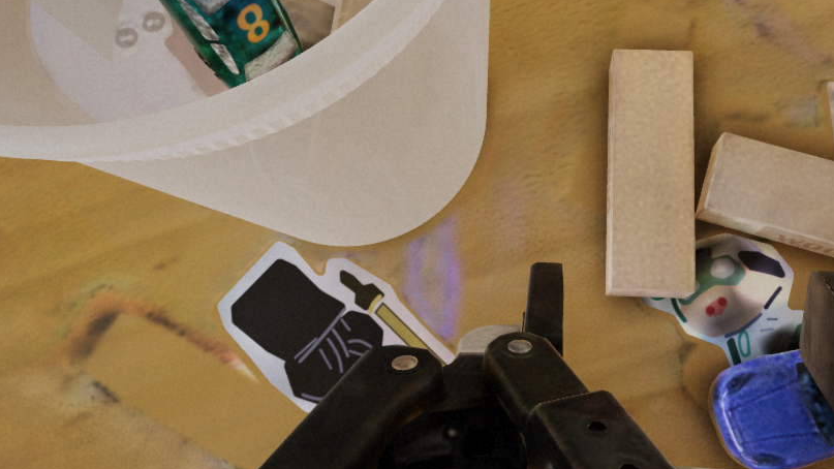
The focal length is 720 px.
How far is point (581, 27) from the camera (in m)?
0.24
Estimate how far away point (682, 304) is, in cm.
22.2
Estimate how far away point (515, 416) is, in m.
0.10
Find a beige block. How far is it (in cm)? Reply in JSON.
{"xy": [648, 134], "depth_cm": 21.8}
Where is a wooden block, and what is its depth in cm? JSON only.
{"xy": [759, 200], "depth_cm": 21.3}
